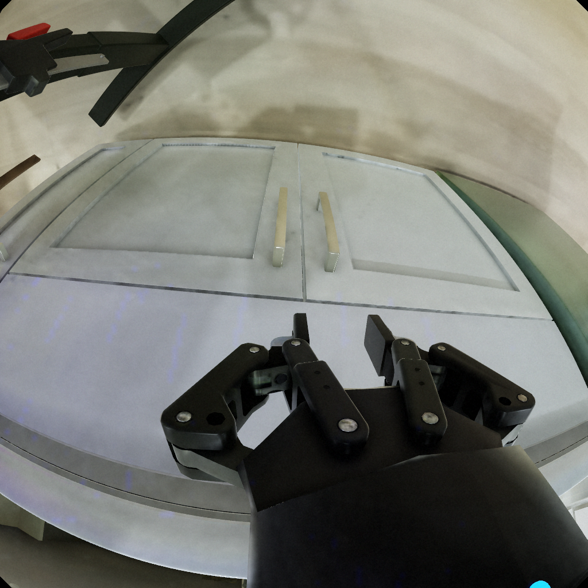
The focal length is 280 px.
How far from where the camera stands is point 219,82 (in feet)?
2.08

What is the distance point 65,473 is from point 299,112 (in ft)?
2.97

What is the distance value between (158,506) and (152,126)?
3.162 ft

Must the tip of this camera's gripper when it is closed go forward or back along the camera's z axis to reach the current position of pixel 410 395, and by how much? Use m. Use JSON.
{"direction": "back", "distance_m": 0.090}

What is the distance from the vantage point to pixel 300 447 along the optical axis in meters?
0.07

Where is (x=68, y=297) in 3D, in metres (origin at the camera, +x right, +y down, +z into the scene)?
(-0.251, 0.004, 0.243)

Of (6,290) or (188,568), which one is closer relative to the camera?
(188,568)

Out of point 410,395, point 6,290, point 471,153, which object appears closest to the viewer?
point 410,395

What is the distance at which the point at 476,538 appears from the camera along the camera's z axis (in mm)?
21

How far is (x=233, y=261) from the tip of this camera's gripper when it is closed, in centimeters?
18.1

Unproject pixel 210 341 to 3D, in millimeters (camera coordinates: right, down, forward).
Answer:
(-73, 42, 237)

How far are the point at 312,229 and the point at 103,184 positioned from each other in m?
0.43

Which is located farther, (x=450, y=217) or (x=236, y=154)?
(x=236, y=154)

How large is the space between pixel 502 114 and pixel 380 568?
3.725ft

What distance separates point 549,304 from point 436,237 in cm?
25.9

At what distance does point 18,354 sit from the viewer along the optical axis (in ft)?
0.60

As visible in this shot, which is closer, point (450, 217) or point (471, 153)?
point (450, 217)

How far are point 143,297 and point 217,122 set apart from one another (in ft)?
2.32

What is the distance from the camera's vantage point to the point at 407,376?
91 millimetres

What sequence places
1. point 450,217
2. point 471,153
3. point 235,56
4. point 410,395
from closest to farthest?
point 410,395 < point 450,217 < point 235,56 < point 471,153

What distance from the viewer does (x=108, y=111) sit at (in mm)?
581

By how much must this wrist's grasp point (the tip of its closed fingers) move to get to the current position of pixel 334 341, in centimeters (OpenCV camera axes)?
(1.2, 2.3, 8.3)

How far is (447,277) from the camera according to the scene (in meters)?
0.36

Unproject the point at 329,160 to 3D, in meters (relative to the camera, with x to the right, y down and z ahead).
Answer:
(0.088, -0.333, 0.644)

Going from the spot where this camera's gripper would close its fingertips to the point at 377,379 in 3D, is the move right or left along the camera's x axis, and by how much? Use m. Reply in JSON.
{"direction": "right", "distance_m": 0.048}

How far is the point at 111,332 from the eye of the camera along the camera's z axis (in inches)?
8.85

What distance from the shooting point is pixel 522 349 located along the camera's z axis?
0.27m
